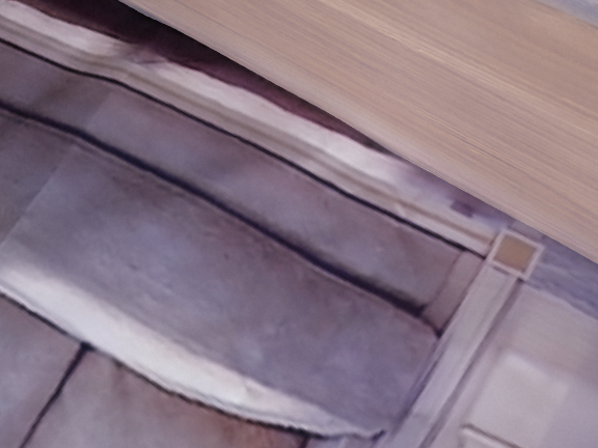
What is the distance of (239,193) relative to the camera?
24.69 inches

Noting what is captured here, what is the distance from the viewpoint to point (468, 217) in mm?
588

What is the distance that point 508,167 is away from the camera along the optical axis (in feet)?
1.65

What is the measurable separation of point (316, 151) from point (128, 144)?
0.14m

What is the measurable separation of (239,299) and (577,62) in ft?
1.03

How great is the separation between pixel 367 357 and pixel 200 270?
0.13 meters

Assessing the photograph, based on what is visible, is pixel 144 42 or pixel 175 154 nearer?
pixel 175 154

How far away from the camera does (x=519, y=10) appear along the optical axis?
1.124 feet

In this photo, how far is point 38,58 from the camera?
749 millimetres

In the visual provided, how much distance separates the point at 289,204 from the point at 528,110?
23.4 cm

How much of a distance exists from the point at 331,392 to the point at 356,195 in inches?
5.25

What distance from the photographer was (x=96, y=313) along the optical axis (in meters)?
0.62

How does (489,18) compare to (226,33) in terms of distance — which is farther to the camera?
(226,33)

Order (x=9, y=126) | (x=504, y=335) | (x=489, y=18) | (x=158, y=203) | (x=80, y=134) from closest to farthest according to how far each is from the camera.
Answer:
1. (x=489, y=18)
2. (x=504, y=335)
3. (x=158, y=203)
4. (x=80, y=134)
5. (x=9, y=126)

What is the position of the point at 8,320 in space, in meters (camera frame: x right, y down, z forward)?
(-0.195, 0.065, 0.628)

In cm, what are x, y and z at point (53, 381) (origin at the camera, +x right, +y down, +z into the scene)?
(-15.9, 10.2, 60.5)

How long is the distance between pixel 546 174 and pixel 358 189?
0.549 feet

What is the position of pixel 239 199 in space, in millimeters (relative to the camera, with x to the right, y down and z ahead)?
(-40, -16, 626)

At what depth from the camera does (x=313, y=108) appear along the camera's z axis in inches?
25.26

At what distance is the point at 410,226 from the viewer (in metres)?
0.60

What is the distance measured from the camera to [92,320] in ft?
2.02

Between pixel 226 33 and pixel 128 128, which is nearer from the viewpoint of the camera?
pixel 226 33

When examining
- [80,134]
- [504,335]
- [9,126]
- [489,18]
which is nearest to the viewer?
[489,18]
